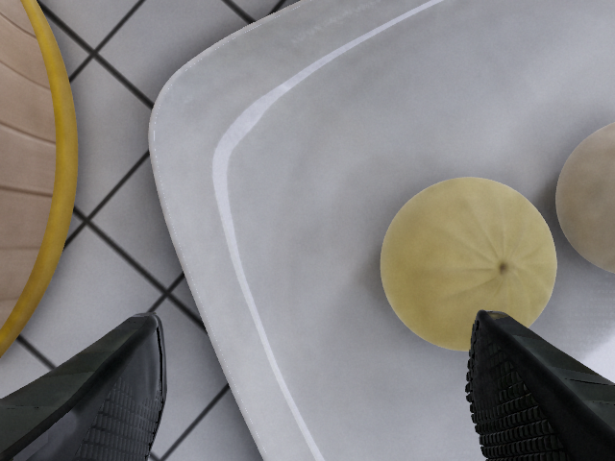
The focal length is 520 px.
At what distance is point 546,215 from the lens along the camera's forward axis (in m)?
0.186

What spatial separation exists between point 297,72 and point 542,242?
0.097 m

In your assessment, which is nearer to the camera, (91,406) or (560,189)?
(91,406)

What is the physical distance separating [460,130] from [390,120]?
0.083 ft

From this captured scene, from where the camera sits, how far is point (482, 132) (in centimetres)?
18.7

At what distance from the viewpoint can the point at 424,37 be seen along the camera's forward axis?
0.187 metres

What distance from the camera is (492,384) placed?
0.102 metres

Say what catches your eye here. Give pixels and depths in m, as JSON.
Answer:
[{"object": "yellow steamed bun", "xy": [467, 247], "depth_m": 0.145}]

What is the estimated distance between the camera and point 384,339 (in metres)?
0.185

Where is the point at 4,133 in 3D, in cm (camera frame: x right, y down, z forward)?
(-8.5, -2.7, 14.6)

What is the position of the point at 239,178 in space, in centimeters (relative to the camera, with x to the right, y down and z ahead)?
(-2.3, -1.8, 18.1)

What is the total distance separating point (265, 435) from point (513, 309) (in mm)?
89

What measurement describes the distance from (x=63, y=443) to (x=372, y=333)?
0.430 feet

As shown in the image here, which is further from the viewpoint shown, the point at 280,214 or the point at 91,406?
the point at 280,214

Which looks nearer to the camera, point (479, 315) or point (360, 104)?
point (479, 315)

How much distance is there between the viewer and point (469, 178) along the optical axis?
0.161m

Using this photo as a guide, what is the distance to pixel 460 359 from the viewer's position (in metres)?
0.185

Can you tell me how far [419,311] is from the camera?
0.499ft
